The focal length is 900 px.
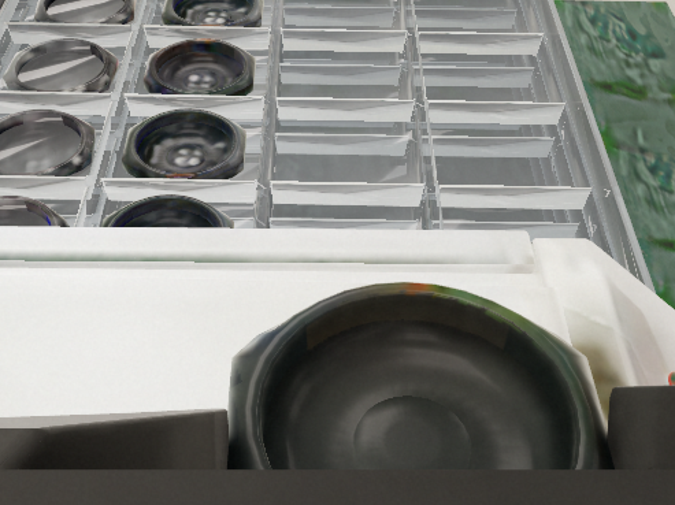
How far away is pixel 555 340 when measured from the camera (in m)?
0.134

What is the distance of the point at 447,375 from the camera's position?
14.1 cm

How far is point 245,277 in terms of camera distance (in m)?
0.279

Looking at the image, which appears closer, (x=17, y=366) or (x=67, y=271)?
(x=17, y=366)

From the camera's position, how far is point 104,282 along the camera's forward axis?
0.888ft

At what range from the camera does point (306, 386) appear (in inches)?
5.40

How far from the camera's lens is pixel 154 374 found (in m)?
0.248

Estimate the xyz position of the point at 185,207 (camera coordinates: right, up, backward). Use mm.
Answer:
(-62, 19, -369)

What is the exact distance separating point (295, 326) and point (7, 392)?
138mm

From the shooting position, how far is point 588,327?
0.879ft

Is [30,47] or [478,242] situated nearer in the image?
[478,242]

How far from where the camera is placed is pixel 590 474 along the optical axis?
4.4cm

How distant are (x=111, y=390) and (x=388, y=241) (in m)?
0.097

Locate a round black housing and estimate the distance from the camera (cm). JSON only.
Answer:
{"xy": [234, 11], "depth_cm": 48.9}

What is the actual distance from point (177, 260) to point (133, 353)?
0.038m

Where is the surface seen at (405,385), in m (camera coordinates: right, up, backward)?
(0.010, -0.020, -0.139)

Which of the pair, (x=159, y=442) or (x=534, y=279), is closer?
(x=159, y=442)

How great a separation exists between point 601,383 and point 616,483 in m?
0.220
